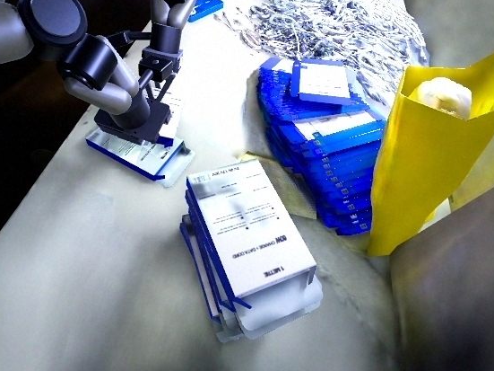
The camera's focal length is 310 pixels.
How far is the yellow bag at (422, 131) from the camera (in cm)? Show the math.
Real span ≈ 13.6 cm
Edges: (390, 110), (474, 165)
Span in pixels = sqrt((474 - 390)^2 + (165 - 110)^2) = 100 px
Depth = focal length * real span / span in pixels = 310 * 13.6 / 100 = 42.2 cm
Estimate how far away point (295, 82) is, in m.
0.670
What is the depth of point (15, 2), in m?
1.499
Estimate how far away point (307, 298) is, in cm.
33.2
